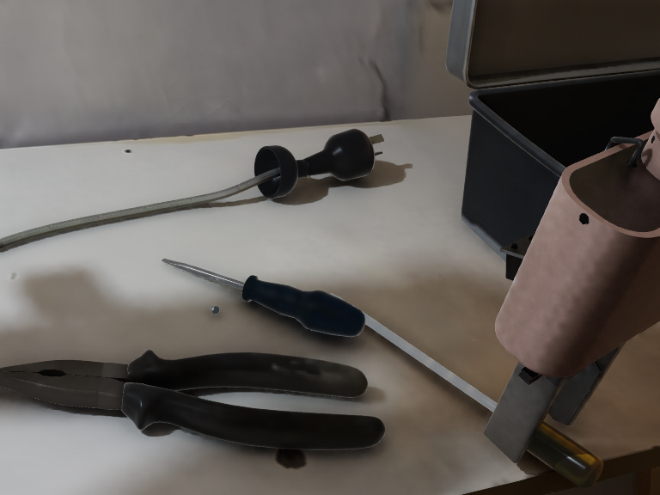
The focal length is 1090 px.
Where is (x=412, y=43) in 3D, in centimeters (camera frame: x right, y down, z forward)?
(7.1, -17.7, 94.5)

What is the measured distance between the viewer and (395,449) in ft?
2.053

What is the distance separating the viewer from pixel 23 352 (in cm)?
64.4

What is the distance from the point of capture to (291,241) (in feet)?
2.583

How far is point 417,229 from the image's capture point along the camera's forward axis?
2.712 ft

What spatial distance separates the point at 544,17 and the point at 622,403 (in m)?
0.310

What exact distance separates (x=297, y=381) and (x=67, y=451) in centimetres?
13.8

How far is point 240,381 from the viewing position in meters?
0.639

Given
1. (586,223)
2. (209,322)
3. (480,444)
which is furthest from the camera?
(209,322)

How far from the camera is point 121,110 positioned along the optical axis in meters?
0.863

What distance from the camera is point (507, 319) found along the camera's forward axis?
529mm

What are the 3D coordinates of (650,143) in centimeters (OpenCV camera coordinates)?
(15.0, -4.9, 51.1)

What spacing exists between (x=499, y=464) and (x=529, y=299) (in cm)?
15.4

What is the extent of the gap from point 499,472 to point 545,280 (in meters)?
0.167

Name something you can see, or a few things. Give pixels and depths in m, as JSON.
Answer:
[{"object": "black electrical connector", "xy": [271, 180], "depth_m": 0.840}, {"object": "pliers", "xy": [277, 429], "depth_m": 0.598}, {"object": "blue handled screwdriver", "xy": [317, 308], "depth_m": 0.689}]

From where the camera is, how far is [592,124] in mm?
875

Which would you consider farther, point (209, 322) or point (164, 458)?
point (209, 322)

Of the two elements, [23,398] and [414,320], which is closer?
[23,398]
